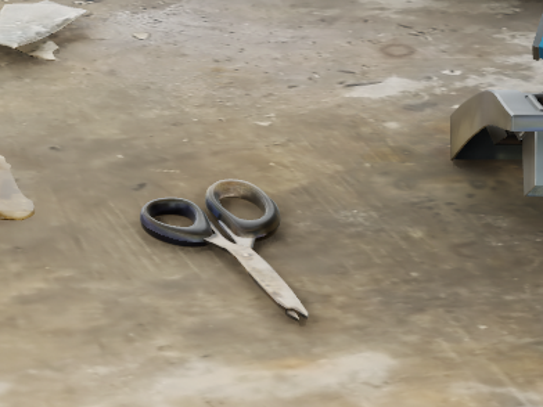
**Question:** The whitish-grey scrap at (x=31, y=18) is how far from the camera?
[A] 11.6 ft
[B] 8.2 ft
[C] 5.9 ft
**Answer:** C

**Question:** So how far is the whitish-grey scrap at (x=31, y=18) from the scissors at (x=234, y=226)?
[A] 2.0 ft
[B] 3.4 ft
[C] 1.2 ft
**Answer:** C

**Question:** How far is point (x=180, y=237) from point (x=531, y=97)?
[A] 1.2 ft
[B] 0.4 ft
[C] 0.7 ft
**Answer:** C

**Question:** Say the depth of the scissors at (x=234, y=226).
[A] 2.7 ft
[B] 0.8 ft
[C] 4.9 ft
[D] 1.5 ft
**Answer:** C

